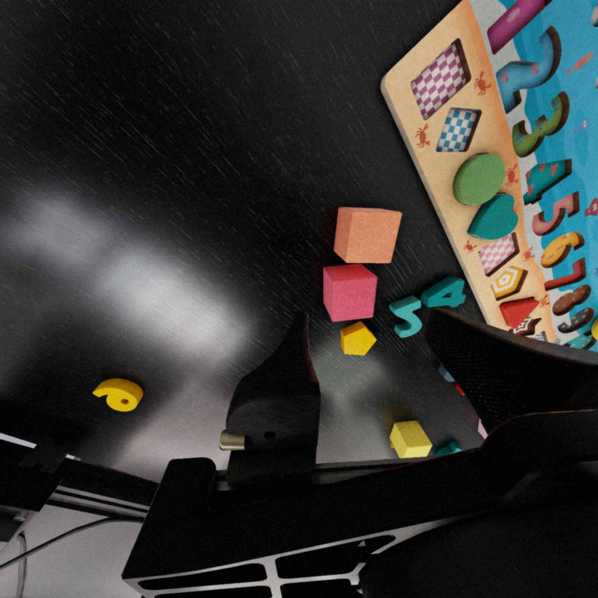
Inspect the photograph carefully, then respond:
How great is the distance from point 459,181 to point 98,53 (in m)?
0.239

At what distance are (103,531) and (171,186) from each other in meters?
0.513

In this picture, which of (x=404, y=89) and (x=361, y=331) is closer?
(x=404, y=89)

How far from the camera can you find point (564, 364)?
64 mm

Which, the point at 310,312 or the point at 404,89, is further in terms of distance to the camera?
the point at 310,312

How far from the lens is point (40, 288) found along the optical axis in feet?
0.567

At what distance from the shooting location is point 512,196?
6.73 inches

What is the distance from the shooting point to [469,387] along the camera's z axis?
100 millimetres

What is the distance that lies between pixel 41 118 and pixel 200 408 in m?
0.265

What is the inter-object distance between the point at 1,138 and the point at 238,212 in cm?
14.1

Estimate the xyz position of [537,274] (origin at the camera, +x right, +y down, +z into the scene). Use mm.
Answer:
(235, -24, 216)

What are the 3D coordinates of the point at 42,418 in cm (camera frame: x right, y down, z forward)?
(-26.9, 12.5, 23.1)

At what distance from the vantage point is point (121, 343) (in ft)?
0.665

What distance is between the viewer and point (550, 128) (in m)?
0.163

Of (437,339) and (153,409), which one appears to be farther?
(153,409)

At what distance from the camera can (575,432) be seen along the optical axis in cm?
3.0

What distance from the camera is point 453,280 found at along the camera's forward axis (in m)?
0.204
